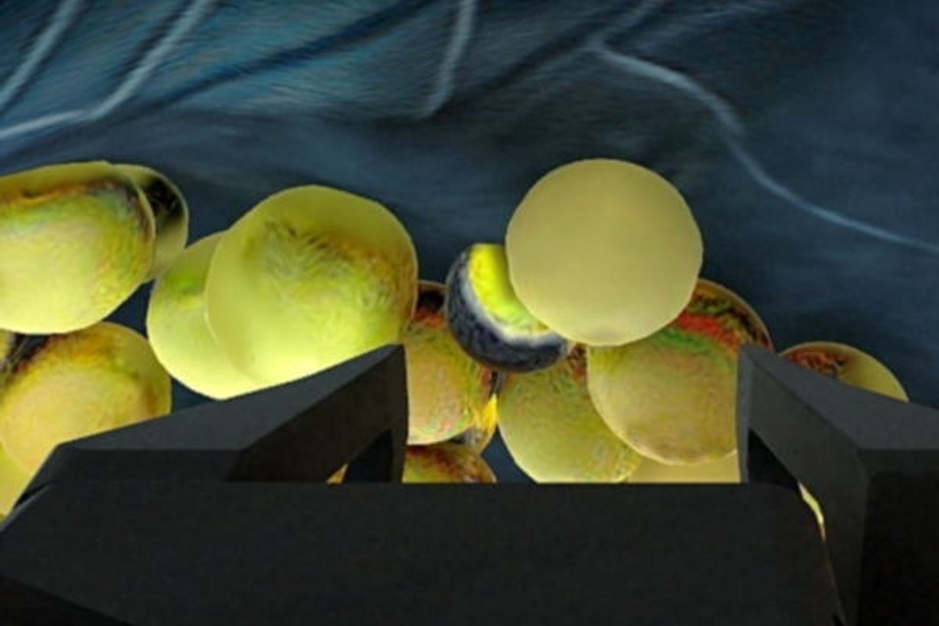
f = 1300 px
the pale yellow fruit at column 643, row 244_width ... 3.1 cm
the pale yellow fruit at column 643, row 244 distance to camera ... 19.8 cm
